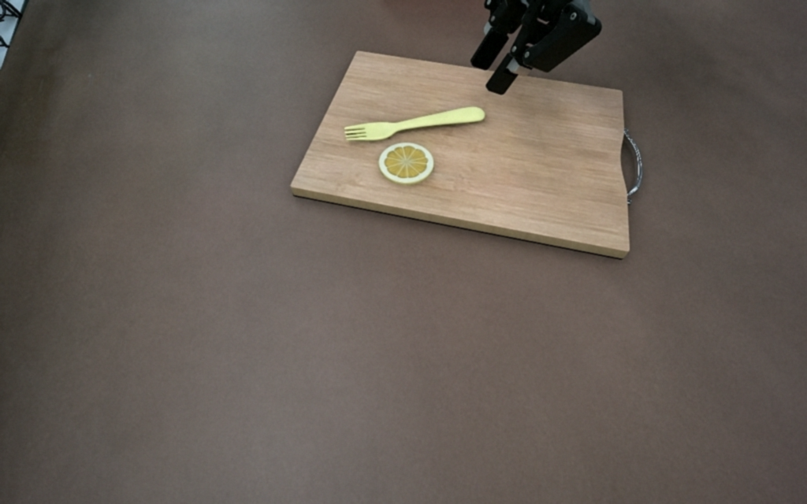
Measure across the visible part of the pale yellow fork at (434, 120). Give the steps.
True size ≈ 15.8 cm
Edges: (345, 135), (484, 113)
Apparent size = √((484 − 345)² + (135 − 113)²) = 141 px
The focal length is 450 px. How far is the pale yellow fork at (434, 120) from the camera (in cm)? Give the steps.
Distance from the camera = focal length × true size / apparent size = 450 × 15.8 / 141 = 50.4 cm
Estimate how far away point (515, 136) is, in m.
0.495
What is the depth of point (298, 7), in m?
0.663
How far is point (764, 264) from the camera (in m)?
0.426
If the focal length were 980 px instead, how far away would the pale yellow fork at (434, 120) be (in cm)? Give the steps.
Distance from the camera = focal length × true size / apparent size = 980 × 15.8 / 141 = 109.8 cm
